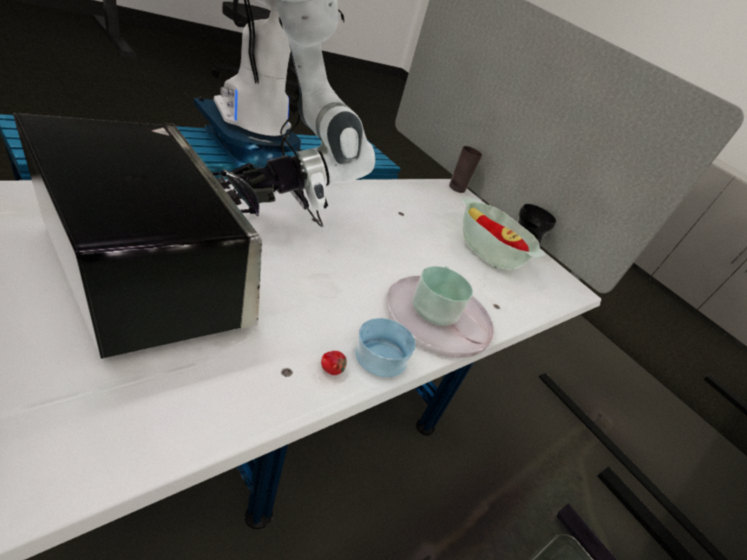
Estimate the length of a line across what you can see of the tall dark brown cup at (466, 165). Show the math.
Real size ≈ 16.3 cm
Edge pixels: (457, 191), (473, 148)
Size in pixels = √((473 − 457)² + (191 − 148)²) = 46 px
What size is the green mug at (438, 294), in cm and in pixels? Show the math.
Real size ≈ 12.0 cm
Edge pixels: (418, 282), (464, 309)
Size in pixels = √((464 − 418)² + (309 − 282)²) = 53 px
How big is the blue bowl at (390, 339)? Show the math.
Real size ≈ 10.5 cm
Edge pixels: (358, 334), (408, 359)
Size in pixels = √((408 − 358)² + (359 − 334)²) = 56 px
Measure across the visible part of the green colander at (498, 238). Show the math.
Real size ≈ 23.8 cm
Edge pixels: (464, 212), (527, 261)
Size in pixels = √((527 − 464)² + (261 − 212)²) = 80 px
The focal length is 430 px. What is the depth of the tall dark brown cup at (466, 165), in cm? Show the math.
Distance from the camera = focal length × real size ÷ size in pixels = 430 × 16.3 ÷ 46 = 152.4 cm
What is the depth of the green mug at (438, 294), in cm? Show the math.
Distance from the camera = focal length × real size ÷ size in pixels = 430 × 12.0 ÷ 53 = 97.4 cm
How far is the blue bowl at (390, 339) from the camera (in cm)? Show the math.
Distance from the camera = focal length × real size ÷ size in pixels = 430 × 10.5 ÷ 56 = 80.6 cm
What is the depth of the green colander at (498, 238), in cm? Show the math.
Distance from the camera = focal length × real size ÷ size in pixels = 430 × 23.8 ÷ 80 = 127.9 cm
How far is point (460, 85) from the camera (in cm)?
160.7
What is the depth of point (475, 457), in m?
1.508
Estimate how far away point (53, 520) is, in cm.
49.4
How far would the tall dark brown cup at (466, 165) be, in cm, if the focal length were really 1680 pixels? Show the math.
Distance from the camera = focal length × real size ÷ size in pixels = 1680 × 16.3 ÷ 46 = 595.3 cm
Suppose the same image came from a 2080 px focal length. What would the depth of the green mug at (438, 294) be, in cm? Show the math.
Distance from the camera = focal length × real size ÷ size in pixels = 2080 × 12.0 ÷ 53 = 470.9 cm
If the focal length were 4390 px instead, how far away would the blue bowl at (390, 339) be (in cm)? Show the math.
Distance from the camera = focal length × real size ÷ size in pixels = 4390 × 10.5 ÷ 56 = 823.1 cm
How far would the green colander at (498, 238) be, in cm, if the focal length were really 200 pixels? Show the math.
Distance from the camera = focal length × real size ÷ size in pixels = 200 × 23.8 ÷ 80 = 59.5 cm
